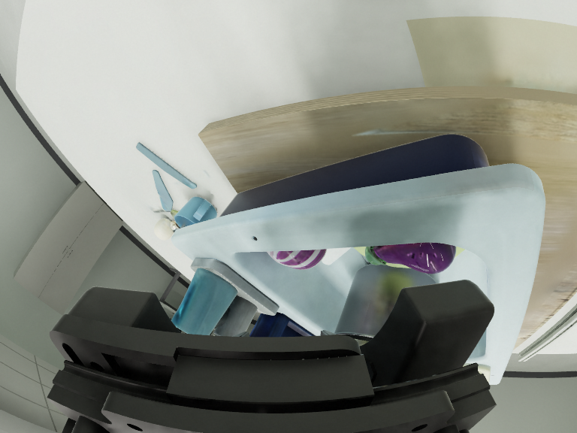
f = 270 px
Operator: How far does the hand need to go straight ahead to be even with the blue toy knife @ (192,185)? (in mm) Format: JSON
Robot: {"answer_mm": 228}
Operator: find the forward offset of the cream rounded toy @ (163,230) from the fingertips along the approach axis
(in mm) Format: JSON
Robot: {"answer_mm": 326}
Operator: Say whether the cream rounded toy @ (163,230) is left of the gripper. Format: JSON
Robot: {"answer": true}
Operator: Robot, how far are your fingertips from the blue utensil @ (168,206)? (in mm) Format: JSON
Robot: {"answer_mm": 371}
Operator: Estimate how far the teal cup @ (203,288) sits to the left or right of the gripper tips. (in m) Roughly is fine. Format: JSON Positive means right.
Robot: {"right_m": -0.07}
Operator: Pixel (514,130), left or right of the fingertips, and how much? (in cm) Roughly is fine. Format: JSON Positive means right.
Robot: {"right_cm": 14}
